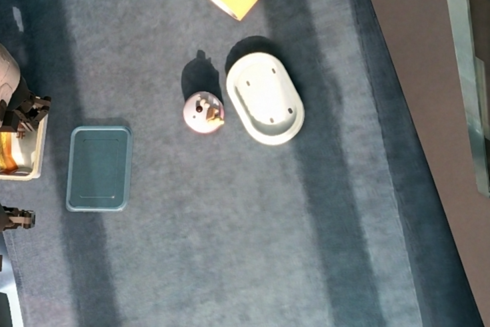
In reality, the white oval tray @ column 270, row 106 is 0.1 m wide.
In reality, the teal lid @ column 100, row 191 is 0.1 m wide.
